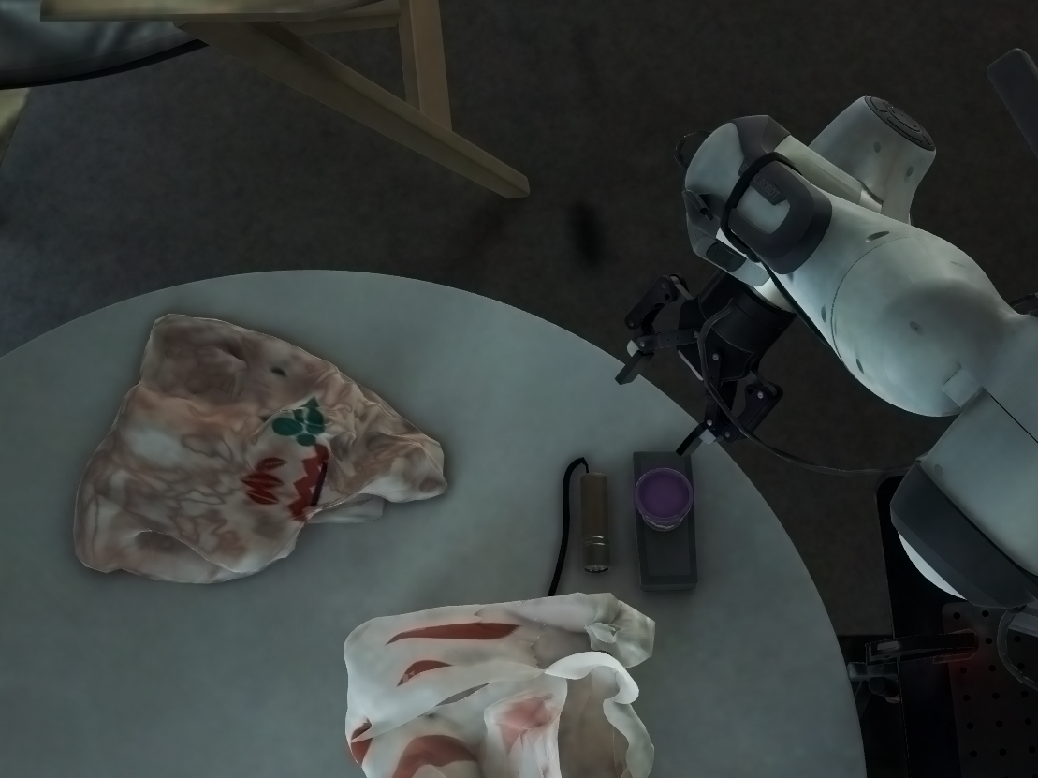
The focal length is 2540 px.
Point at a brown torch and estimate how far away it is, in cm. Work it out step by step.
Pixel: (592, 520)
Edges: (594, 472), (596, 572)
Apparent span = √((596 − 594)² + (572 − 472)²) = 100 px
True span ≈ 9.0 cm
Depth = focal length × true span / apparent span = 2540 × 9.0 / 100 = 228.6 cm
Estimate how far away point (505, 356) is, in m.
2.365
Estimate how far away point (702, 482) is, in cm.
232.0
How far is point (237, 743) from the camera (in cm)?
222.8
